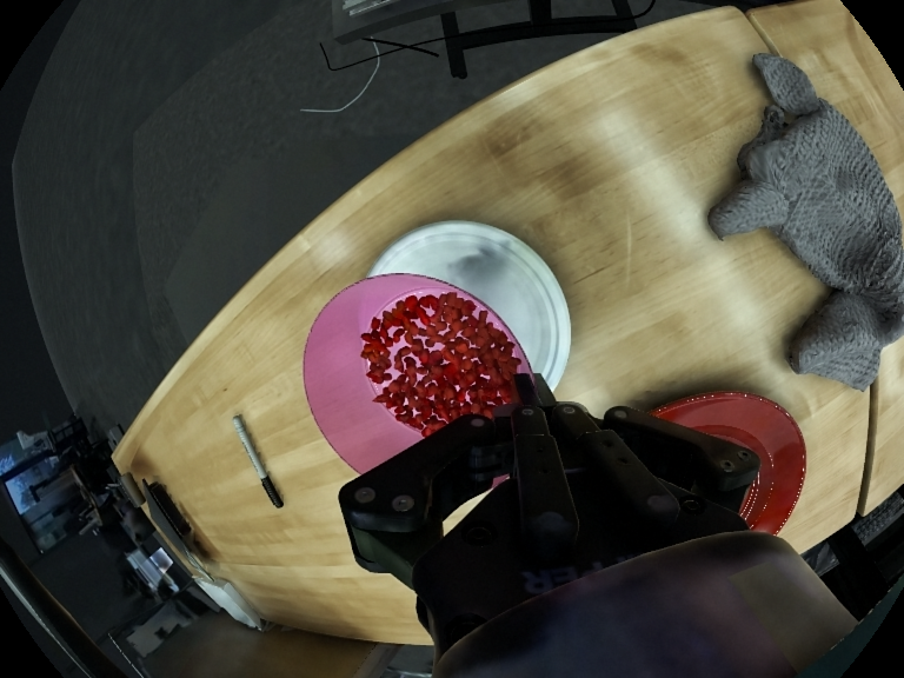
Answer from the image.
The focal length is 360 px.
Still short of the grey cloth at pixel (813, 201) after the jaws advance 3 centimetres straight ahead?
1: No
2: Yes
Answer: 1: No
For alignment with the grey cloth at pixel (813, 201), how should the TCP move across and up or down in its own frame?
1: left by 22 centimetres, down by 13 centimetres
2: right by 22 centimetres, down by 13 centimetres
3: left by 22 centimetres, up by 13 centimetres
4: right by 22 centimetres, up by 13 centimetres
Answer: 4: right by 22 centimetres, up by 13 centimetres
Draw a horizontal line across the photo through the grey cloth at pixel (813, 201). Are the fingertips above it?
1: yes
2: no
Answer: 2: no
